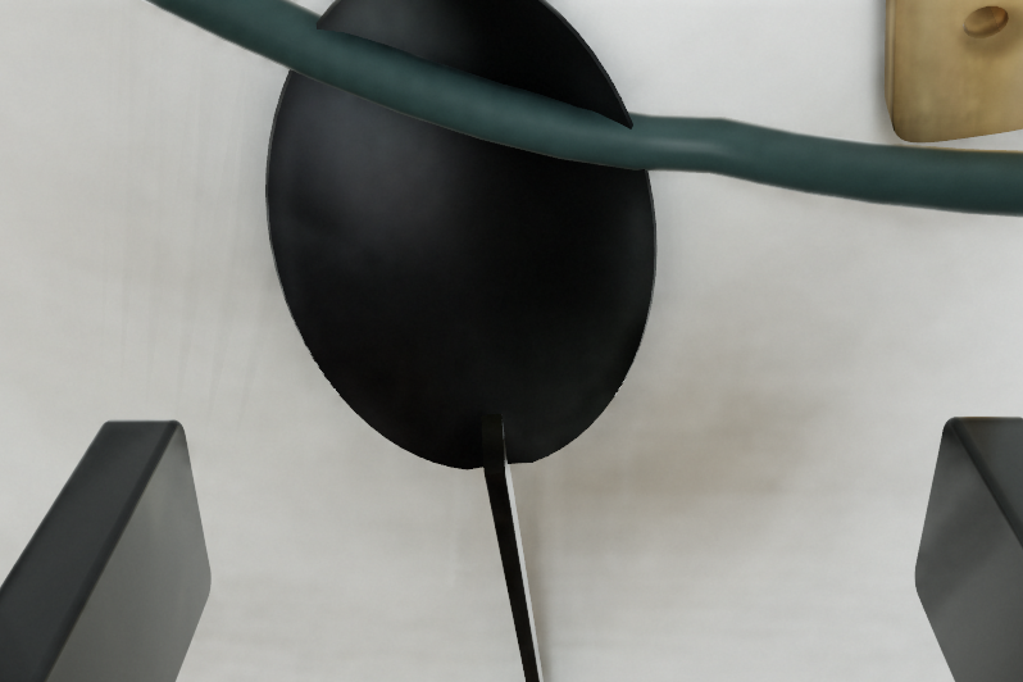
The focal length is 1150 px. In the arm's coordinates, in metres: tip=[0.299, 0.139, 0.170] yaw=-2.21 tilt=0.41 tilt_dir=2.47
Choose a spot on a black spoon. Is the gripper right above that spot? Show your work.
Black spoon: pixel (462, 273)
Spot straight below the gripper: (562, 18)
Offset right in the image ≈ -0.017 m
Offset up in the image ≈ -0.053 m
Image right, in the arm's axes = (cos(yaw), sin(yaw)) = (cos(-2.21), sin(-2.21)) = (-0.597, -0.803)
Image up, in the arm's axes = (-sin(yaw), cos(yaw)) = (0.803, -0.597)
Move = offset right × image right + offset up × image up = -0.017 × (-0.597, -0.803) + (-0.053) × (0.803, -0.597) = (-0.032, 0.045) m
Target = tip + move = (0.299, 0.139) + (-0.032, 0.045) = (0.267, 0.184) m
Distance to move = √((-0.032)² + 0.045²) = 0.055 m
Lined up (within 0.02 m)? 0.055 ≥ 0.02, so no
